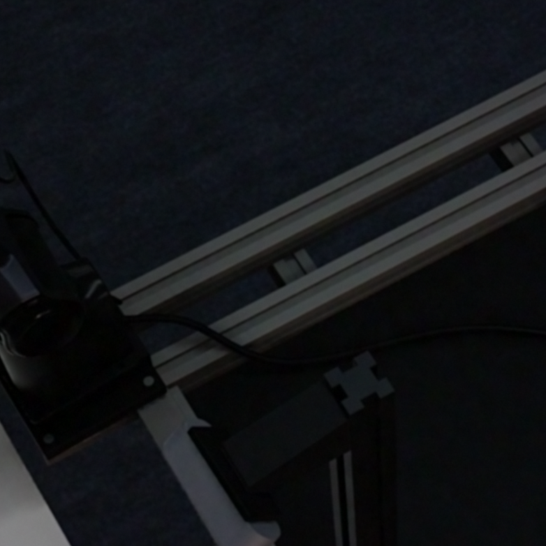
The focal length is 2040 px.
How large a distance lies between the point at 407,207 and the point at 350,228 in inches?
3.09

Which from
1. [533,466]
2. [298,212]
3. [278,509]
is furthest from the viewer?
[298,212]

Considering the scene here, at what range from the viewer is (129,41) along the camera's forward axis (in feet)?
9.068

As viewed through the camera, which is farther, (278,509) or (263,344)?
(263,344)

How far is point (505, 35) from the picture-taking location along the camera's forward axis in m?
2.732

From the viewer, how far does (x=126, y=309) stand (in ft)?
5.327

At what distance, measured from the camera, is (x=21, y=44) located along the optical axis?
9.095ft

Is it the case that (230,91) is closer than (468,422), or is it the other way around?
(468,422)

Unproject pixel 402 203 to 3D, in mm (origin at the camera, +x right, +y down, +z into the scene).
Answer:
(166, -89, 2609)

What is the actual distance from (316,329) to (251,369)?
0.062 metres

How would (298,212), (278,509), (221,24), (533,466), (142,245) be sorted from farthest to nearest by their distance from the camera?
(221,24) → (142,245) → (298,212) → (533,466) → (278,509)

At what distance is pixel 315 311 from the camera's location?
1.620 m

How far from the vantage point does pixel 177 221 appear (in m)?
2.616

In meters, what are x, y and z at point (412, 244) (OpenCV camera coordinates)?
(0.113, -0.023, 1.638)

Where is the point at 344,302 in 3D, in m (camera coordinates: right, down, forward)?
(0.058, 0.024, 1.638)

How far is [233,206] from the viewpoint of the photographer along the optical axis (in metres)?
2.622

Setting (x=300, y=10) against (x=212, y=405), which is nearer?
(x=212, y=405)

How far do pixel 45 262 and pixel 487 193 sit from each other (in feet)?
1.314

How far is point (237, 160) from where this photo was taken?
265.7 cm

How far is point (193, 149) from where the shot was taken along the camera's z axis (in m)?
2.670

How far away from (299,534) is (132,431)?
944mm

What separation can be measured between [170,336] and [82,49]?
46.3 centimetres

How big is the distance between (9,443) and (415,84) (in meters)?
1.202
